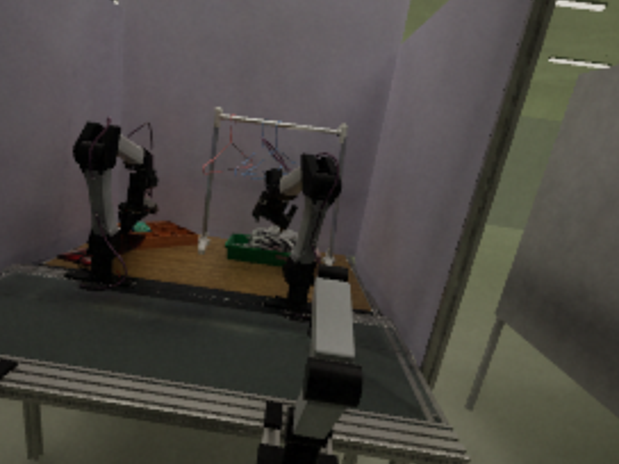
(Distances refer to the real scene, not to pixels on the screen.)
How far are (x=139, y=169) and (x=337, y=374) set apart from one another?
113.6 cm

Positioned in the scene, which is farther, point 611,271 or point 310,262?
point 611,271

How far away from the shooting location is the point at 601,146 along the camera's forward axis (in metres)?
1.681

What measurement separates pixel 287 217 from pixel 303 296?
15.93 inches

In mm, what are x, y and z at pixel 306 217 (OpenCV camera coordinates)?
(-26, -30, 1144)

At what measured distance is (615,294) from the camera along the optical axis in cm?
144.7

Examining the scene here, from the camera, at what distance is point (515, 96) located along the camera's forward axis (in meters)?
0.880

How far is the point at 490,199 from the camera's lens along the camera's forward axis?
905 mm

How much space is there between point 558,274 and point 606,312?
0.292m

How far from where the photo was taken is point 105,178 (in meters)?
1.076

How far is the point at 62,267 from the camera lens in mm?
1218

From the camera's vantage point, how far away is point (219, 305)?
1122mm

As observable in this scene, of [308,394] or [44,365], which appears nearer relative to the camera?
[308,394]

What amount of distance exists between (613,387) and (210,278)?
4.489 ft

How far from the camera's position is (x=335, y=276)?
54.2 centimetres

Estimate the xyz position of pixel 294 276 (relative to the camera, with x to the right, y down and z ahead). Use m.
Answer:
(-0.060, 0.142, 1.177)
